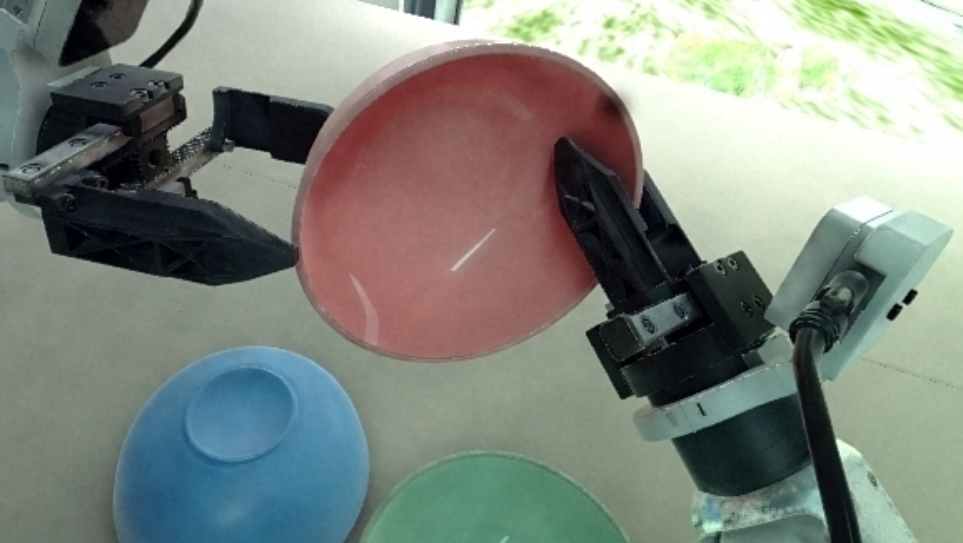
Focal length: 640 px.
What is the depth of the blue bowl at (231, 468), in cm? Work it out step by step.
True size ≈ 12.3 cm
Edge pixels: (116, 468), (368, 468)
Size in the image = 368 - 116 = 252 px
Depth = focal length × true size / size in the image = 640 × 12.3 / 252 = 31.2 cm
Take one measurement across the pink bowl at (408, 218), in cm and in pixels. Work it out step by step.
True size ≈ 13.1 cm
Edge pixels: (380, 355), (543, 48)
Size in the image = √((543 - 380)² + (355 - 48)²) = 348 px
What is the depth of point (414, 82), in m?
0.248
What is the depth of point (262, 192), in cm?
53.6
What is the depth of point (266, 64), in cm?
70.5
